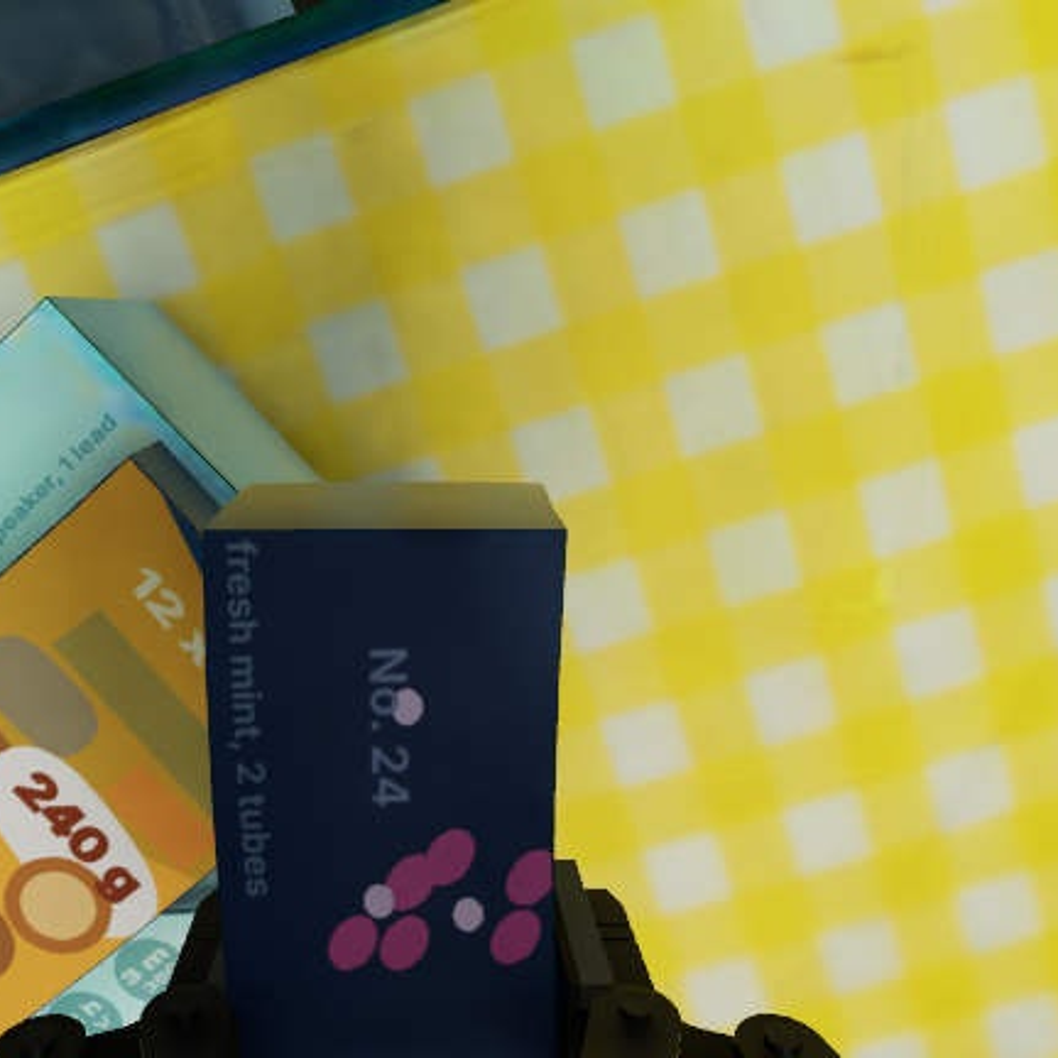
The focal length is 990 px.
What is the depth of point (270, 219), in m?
0.32
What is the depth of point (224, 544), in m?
0.13
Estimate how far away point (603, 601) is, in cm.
35.0
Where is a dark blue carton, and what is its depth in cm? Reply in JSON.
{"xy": [415, 833], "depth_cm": 13.8}
